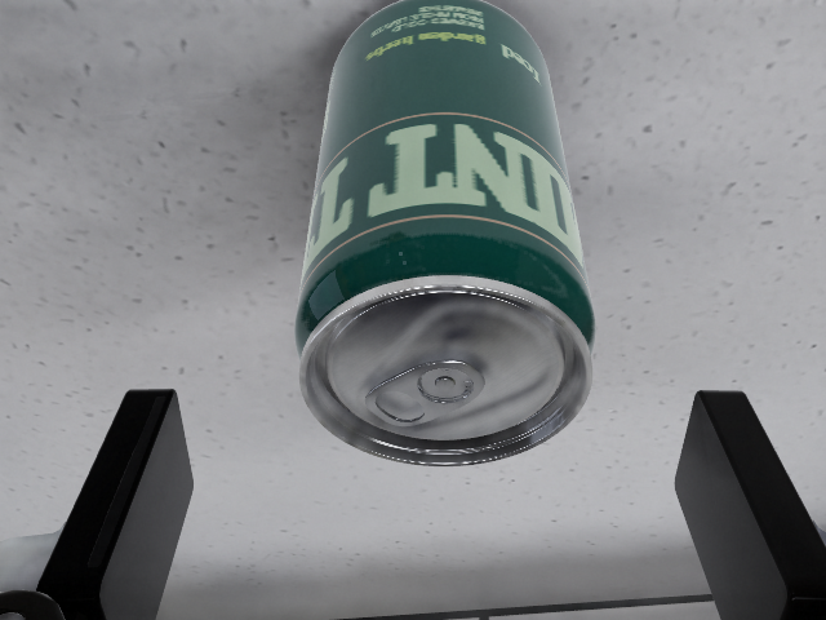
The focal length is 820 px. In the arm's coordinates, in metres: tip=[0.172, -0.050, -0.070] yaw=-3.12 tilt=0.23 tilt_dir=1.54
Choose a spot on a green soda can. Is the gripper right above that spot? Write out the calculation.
Green soda can: pixel (390, 333)
Where the gripper would land: (432, 339)
Error right in the image ≈ -0.007 m
Error up in the image ≈ 0.001 m
Image right, in the arm's axes = (cos(yaw), sin(yaw)) = (cos(-3.12), sin(-3.12)) = (-1.000, -0.022)
Image up, in the arm's axes = (-sin(yaw), cos(yaw)) = (0.022, -1.000)
Move = error right × image right + error up × image up = -0.007 × (-1.000, -0.022) + 0.001 × (0.022, -1.000) = (0.007, -0.001) m
Target = tip + move = (0.172, -0.050) + (0.007, -0.001) = (0.179, -0.051) m
Distance to move = √(0.007² + (-0.001)²) = 0.007 m
Lined up (within 0.02 m)? 0.007 < 0.02, so yes
